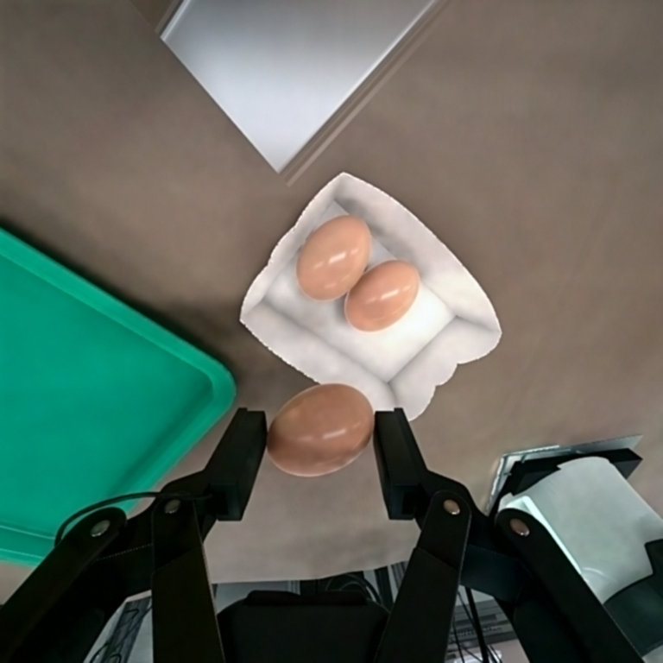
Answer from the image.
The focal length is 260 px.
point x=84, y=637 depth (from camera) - 0.070 metres.
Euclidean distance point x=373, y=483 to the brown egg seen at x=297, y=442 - 0.258 metres.
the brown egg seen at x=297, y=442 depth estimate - 0.118 metres.
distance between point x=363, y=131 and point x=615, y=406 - 0.417 metres.
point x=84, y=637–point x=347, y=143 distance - 0.234 metres.
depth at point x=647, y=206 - 0.208 metres.
